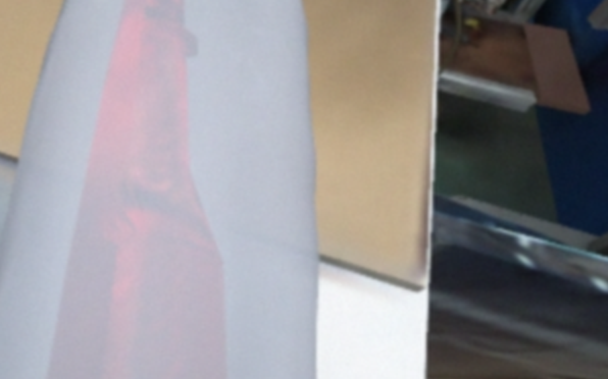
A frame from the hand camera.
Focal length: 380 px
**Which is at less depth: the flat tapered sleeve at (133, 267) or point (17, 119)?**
The flat tapered sleeve at (133, 267)

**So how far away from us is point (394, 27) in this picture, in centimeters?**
19.1 centimetres

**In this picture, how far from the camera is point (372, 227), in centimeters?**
12.7 centimetres

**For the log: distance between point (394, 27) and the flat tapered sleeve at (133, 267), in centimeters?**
17.1 centimetres

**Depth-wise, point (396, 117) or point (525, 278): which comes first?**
Point (396, 117)

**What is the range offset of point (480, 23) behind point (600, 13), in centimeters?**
42.6 centimetres

